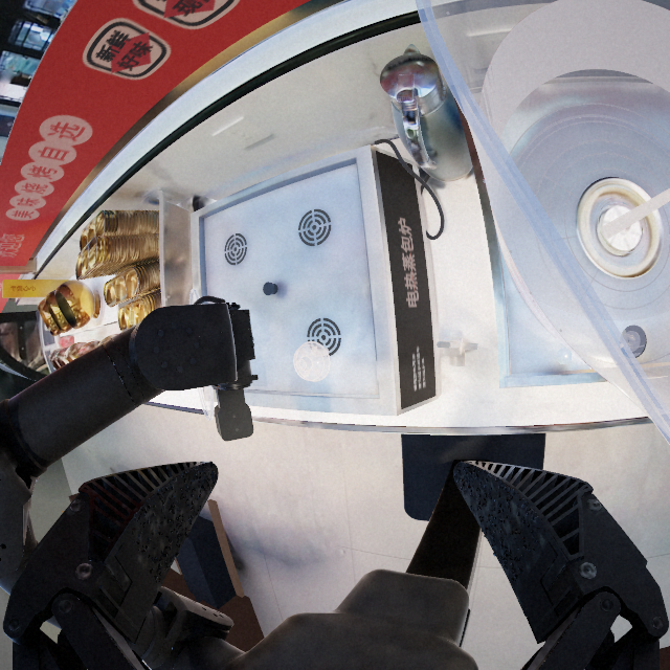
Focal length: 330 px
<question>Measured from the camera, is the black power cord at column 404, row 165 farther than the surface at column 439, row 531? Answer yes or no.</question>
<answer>no</answer>
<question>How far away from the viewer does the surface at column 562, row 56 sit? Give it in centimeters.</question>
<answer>16.0 centimeters</answer>
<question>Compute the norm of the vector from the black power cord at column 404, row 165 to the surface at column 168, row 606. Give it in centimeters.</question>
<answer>76.9 centimeters</answer>
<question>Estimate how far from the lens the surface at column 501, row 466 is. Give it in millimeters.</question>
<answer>98 millimeters</answer>
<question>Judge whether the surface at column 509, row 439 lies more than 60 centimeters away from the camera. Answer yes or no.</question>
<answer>yes</answer>
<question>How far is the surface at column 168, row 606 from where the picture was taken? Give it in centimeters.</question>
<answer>27.4 centimeters</answer>
